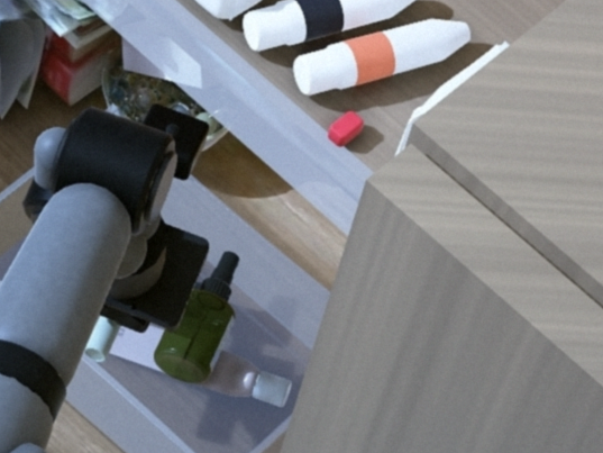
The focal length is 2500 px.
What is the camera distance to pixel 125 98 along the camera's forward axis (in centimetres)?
184.5

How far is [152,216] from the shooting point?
4.846 ft

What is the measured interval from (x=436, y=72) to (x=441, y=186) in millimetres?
843

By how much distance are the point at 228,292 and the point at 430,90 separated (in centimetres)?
34.5

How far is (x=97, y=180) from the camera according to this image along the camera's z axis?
4.779 feet

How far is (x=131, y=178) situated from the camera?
1454 mm

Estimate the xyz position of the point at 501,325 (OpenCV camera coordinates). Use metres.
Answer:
(0.052, 0.026, 0.652)

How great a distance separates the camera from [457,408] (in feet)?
2.270

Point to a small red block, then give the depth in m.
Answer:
(337, 130), 1.449 m

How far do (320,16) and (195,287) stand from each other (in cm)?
37.3

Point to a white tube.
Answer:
(372,52)

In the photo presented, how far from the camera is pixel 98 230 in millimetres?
1433

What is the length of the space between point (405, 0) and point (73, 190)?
23.3cm

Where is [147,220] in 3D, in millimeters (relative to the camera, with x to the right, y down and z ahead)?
(-91, -3, 1475)

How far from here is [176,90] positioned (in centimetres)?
186.4

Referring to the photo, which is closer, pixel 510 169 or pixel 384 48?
pixel 510 169

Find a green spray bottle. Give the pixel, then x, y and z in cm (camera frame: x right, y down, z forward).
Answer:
(202, 340), at (-6.9, 7.9, 174.6)

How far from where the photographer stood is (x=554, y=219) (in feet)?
2.147

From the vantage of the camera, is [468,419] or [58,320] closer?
[468,419]

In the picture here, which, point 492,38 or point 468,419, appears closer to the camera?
point 468,419
